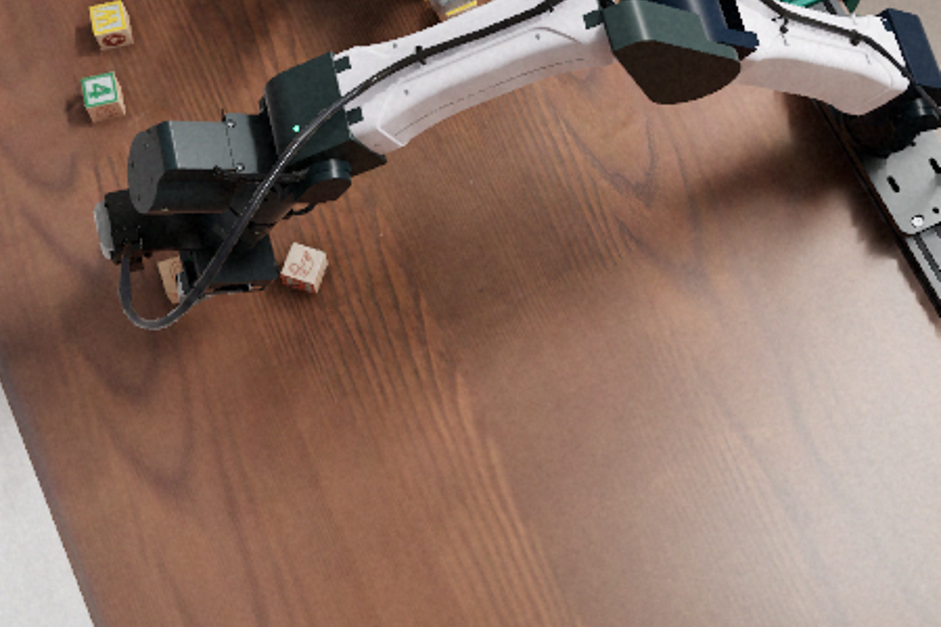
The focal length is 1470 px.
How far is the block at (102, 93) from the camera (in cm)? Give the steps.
Real span ≈ 3.9 cm
Opposite edges: (98, 75), (108, 118)
Span in pixels = √((108 - 98)² + (118 - 75)²) = 44 px
Distance = focal length · real span / span in pixels = 1470 · 3.9 / 44 = 130.3 cm
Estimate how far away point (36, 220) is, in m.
1.275
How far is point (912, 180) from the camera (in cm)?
122.8
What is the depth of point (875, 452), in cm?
119.4
